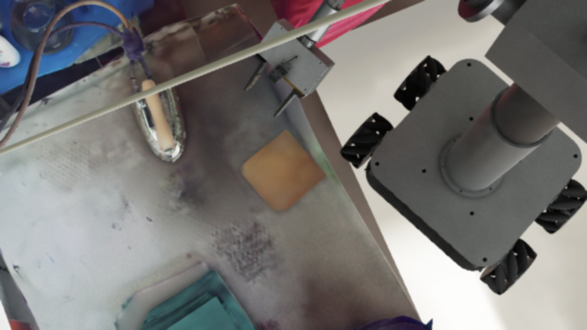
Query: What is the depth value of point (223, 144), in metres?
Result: 2.22 m.
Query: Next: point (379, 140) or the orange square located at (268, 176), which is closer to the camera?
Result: The orange square located at (268, 176).
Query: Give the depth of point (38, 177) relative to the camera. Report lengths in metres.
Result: 2.19 m.
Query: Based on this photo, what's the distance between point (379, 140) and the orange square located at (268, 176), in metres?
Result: 0.68 m.
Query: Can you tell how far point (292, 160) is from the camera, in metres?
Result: 2.21 m.
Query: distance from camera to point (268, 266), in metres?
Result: 2.16 m.
